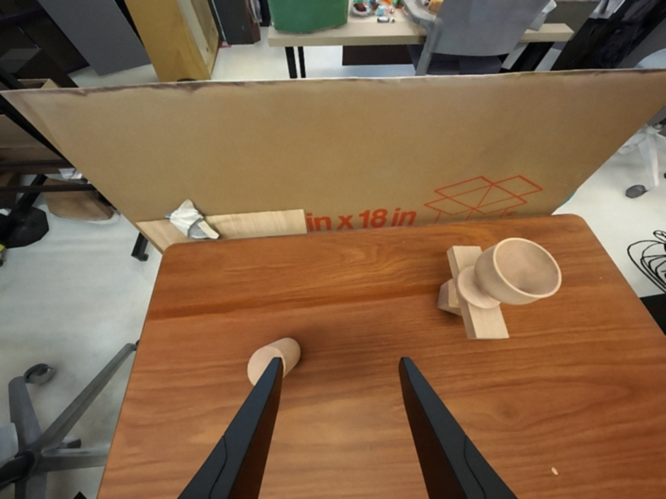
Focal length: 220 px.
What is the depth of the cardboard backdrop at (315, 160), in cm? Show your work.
True size ~ 60.2 cm
Edge pixels: (79, 171), (619, 148)
Size in the image = sqrt((619 - 79)**2 + (171 - 148)**2) = 540 px
Depth = focal length * true size / size in the image = 220 * 60.2 / 540 = 24.5 cm
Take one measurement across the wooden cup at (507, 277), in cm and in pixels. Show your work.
True size ~ 4.6 cm
Edge pixels: (496, 244), (517, 304)
Size in the image = sqrt((517 - 496)**2 + (304 - 244)**2) = 64 px
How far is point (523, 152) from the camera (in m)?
0.249
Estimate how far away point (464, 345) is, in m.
0.240
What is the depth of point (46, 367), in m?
0.850
